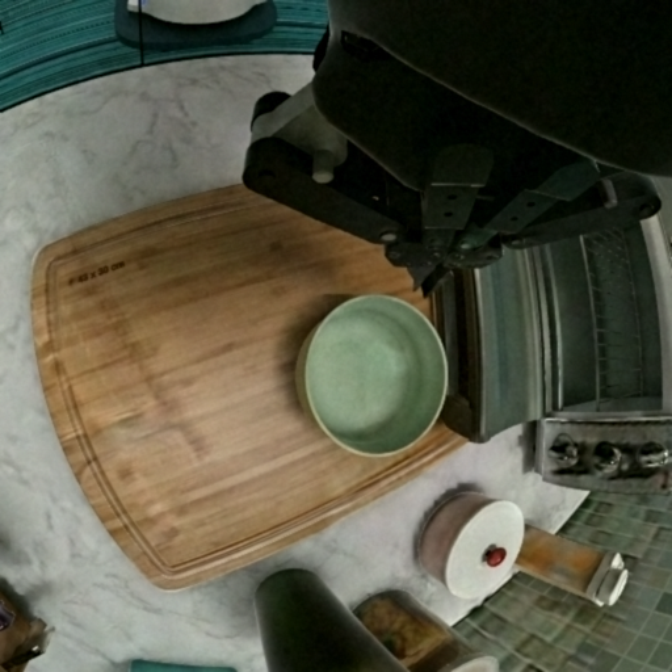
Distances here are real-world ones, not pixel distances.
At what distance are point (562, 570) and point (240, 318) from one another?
1.437 feet

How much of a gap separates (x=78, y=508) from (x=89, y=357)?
130 mm

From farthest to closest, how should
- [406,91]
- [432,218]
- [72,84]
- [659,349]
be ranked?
[659,349]
[72,84]
[432,218]
[406,91]

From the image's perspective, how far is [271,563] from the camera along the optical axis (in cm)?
25.4

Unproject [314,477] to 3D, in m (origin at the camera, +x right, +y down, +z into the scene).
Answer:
(-0.017, 0.113, 0.259)

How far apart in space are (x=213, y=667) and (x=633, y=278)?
29.40 inches

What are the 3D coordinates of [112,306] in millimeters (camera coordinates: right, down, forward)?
(-166, -22, 216)

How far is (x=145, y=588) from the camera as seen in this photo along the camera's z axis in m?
0.208

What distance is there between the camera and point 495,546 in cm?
27.5

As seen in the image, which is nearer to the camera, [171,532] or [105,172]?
[171,532]

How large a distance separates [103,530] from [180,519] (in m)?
0.079

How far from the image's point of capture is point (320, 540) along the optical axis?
274mm

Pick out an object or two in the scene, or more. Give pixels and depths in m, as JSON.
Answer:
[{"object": "pink pot", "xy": [448, 513], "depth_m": 0.296}, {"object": "white lid", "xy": [467, 575], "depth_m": 0.260}, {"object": "spice bottle", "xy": [579, 563], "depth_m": 0.258}, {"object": "green bowl", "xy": [373, 398], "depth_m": 0.282}]

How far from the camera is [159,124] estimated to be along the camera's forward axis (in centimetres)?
25.9

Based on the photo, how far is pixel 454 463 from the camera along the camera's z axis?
13.26 inches

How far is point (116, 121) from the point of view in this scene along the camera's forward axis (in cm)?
24.2

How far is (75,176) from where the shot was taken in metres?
0.225

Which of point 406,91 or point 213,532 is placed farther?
point 213,532
